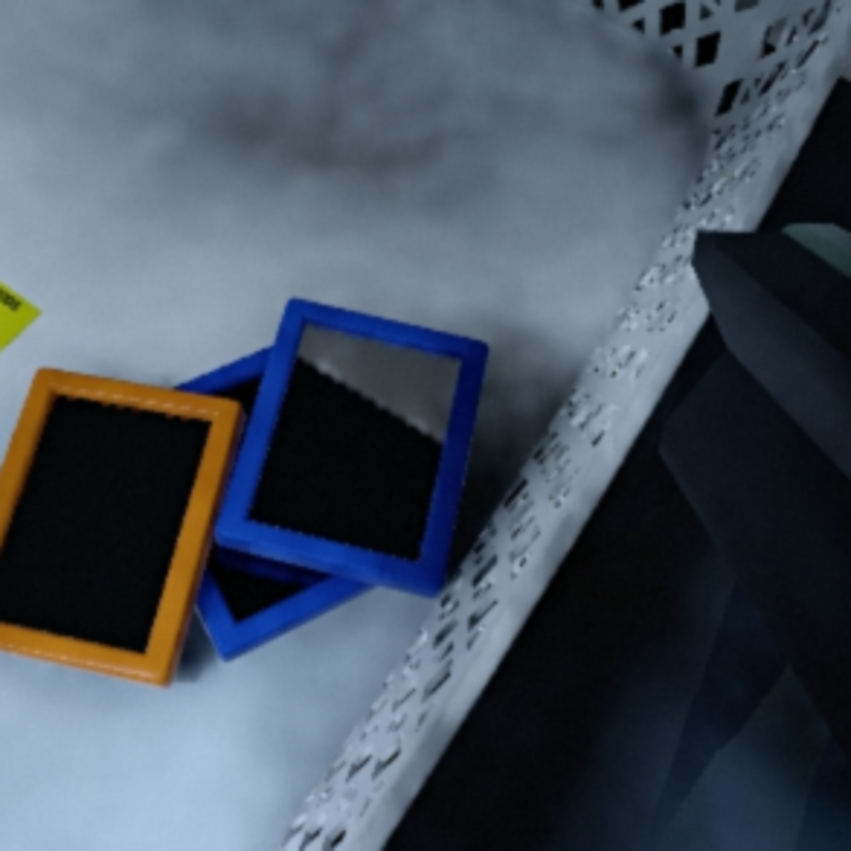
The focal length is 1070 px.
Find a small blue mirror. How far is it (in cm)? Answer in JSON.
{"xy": [384, 489], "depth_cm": 19.7}
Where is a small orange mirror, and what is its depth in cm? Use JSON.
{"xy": [126, 457], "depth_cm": 19.8}
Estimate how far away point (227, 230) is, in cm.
23.8
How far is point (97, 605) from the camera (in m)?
0.186
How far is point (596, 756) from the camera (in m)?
0.190
